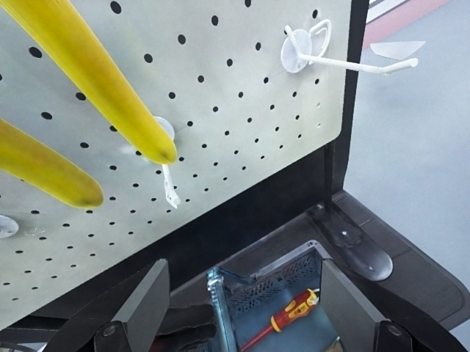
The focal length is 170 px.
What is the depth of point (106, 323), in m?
0.06
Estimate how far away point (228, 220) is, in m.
0.37
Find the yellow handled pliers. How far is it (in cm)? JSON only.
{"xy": [73, 54], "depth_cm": 4.4}
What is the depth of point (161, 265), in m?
0.09
